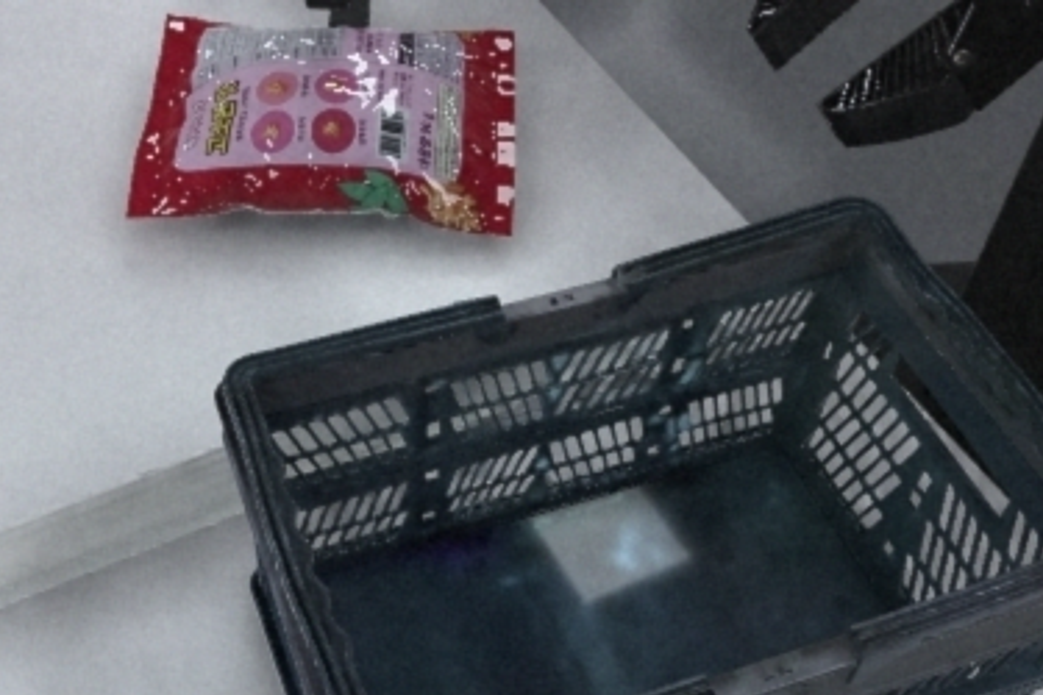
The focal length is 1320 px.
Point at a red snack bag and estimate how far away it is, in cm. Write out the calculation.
Pixel: (349, 120)
Opposite edges: (147, 116), (514, 133)
Size in the image = sqrt((514 - 147)**2 + (133 - 116)**2) = 367 px
True size ~ 22.9 cm
Distance = focal length * true size / size in the image = 1320 * 22.9 / 367 = 82.4 cm
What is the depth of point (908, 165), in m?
2.009
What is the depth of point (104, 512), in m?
0.643
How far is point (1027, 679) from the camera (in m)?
0.531
